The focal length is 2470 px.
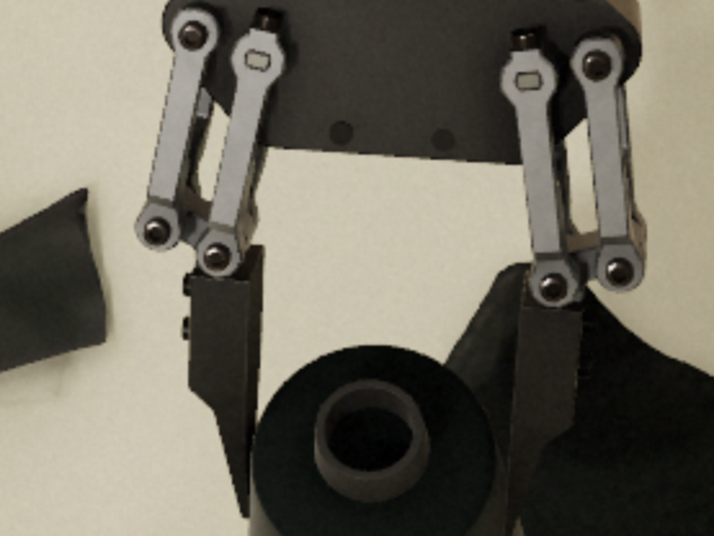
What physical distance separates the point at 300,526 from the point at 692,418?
0.270 meters

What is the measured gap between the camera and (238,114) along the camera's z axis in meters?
0.481

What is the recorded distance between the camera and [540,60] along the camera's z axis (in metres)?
0.470

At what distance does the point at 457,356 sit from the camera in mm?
763

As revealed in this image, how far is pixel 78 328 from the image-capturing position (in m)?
0.773

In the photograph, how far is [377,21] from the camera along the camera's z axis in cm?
47.7

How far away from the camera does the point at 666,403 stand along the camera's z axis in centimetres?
75.1

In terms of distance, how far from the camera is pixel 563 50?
18.73 inches

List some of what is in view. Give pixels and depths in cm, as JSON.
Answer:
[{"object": "black thread cone", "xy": [357, 529], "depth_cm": 50.1}]

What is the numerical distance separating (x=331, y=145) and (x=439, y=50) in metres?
0.029

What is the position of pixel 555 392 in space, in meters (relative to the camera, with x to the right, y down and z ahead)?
(0.040, 0.025, 0.504)

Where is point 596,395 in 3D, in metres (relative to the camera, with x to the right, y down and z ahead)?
(0.072, 0.039, 0.753)

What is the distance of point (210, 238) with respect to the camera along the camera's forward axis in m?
0.499
